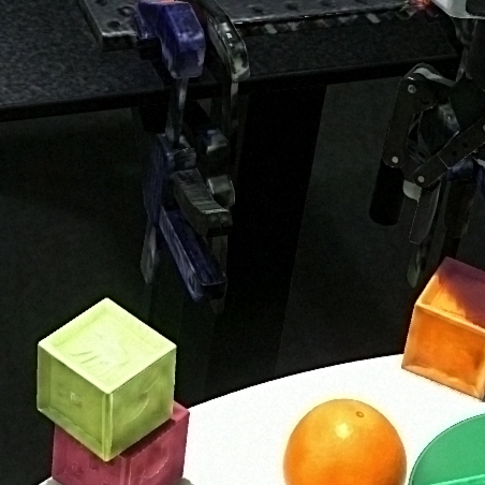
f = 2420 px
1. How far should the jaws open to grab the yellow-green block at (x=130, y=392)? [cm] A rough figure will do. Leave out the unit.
8
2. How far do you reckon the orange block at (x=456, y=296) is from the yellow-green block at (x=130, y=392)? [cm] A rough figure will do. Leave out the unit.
25
